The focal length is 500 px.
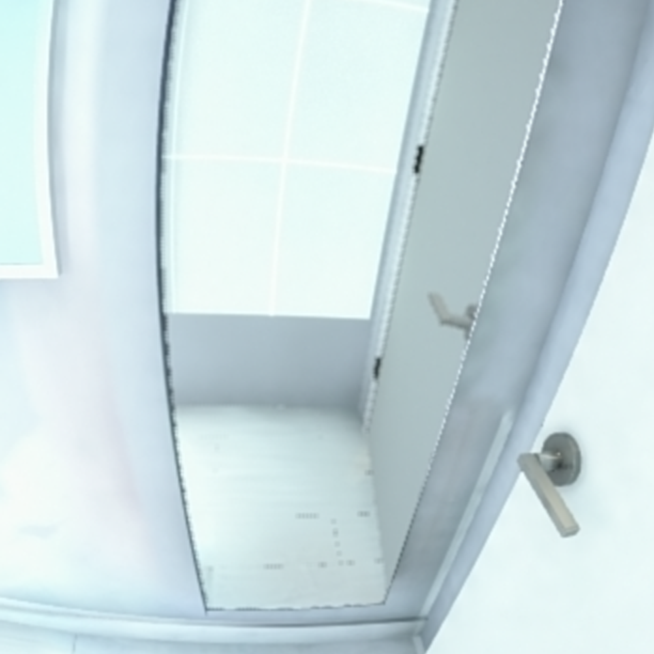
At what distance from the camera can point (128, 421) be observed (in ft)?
2.519

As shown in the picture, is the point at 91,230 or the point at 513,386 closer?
the point at 91,230

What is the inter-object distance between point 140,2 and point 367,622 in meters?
1.365

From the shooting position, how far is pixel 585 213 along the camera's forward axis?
63.3 cm

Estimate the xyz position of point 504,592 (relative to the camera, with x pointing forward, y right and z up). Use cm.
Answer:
(64.4, 26.6, -40.4)

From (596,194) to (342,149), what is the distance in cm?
37.5

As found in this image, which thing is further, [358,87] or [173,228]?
[173,228]

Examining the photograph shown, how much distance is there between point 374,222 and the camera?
21.88 inches

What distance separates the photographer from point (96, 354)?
702 millimetres

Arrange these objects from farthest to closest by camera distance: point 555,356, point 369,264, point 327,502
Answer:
1. point 327,502
2. point 555,356
3. point 369,264

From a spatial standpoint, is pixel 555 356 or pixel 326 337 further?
pixel 555 356

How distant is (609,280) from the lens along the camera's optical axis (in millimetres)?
476

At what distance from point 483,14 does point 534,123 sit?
0.180m

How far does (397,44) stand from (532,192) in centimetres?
28.5

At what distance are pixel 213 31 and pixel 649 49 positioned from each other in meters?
0.530

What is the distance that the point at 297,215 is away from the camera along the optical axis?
0.544 metres

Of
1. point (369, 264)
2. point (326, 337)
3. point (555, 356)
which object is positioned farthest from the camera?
point (555, 356)

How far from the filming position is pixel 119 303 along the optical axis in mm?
666

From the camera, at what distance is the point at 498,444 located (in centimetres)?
84.5

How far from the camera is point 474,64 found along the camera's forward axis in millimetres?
470

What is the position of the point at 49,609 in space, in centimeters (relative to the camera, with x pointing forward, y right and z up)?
(104.1, -78.0, -71.3)

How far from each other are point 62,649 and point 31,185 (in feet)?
3.939

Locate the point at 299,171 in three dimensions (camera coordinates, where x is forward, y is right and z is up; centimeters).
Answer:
(52.0, -3.2, 16.7)
